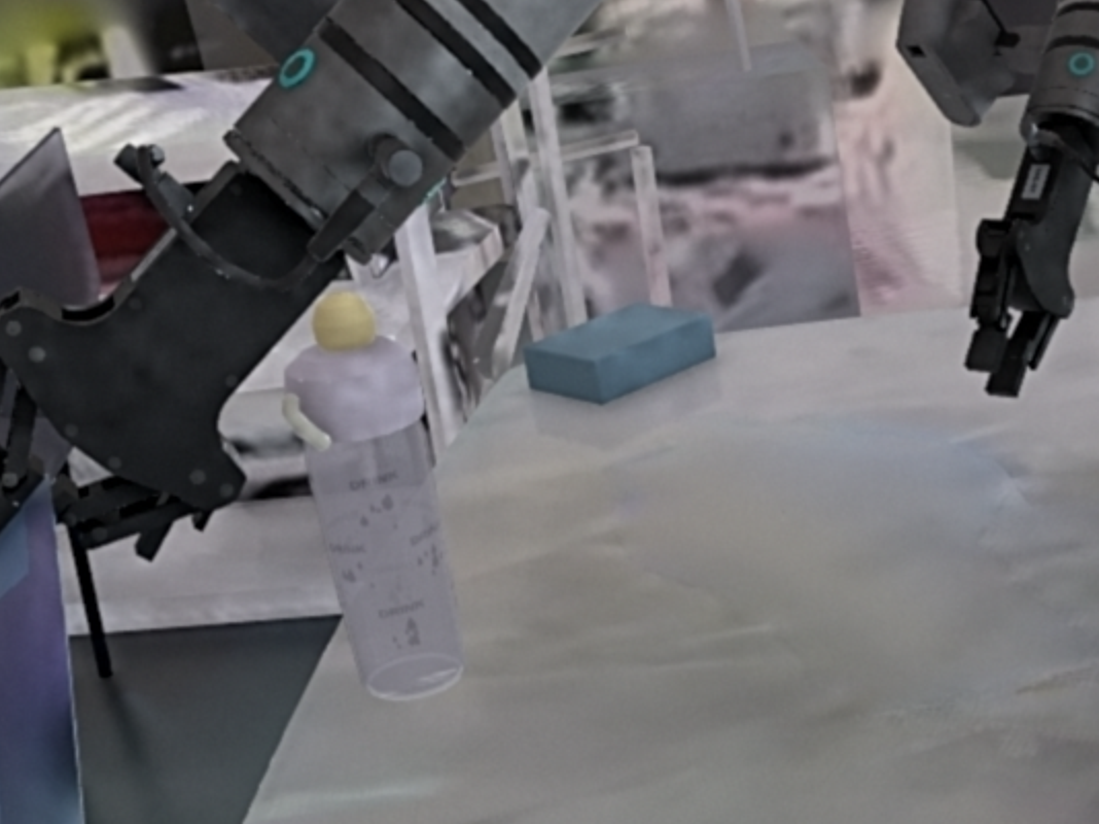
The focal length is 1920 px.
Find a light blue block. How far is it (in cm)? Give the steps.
Pixel: (645, 330)
Edge pixels: (528, 388), (711, 317)
Size in pixels = √((711 - 528)² + (388 - 317)²) = 196 px
Actual size ≈ 16.7 cm
Depth = focal length · actual size / size in pixels = 1920 · 16.7 / 196 = 163.6 cm
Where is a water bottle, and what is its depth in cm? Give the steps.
Pixel: (367, 503)
Edge pixels: (331, 574), (448, 552)
Size in pixels = √((448 - 331)² + (574 - 552)²) = 119 px
Actual size ≈ 6.8 cm
Depth = focal length · actual size / size in pixels = 1920 · 6.8 / 119 = 109.7 cm
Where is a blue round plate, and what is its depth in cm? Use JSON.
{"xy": [33, 783], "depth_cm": 53.1}
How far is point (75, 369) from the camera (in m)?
0.572
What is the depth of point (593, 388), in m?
1.577
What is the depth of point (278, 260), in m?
0.579
